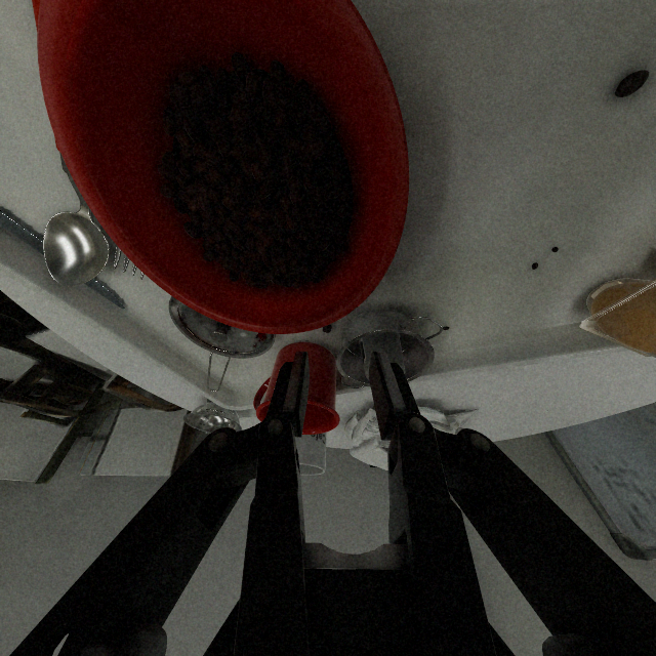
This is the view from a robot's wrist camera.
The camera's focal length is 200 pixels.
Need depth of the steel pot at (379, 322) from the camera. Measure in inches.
7.6 in.

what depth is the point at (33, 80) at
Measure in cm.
11.3 cm.

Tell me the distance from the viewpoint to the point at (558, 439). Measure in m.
0.628 m.

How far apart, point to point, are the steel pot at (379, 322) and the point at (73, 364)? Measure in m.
1.432 m.

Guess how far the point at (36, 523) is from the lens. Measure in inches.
34.5 in.

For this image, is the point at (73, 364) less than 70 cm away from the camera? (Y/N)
N.

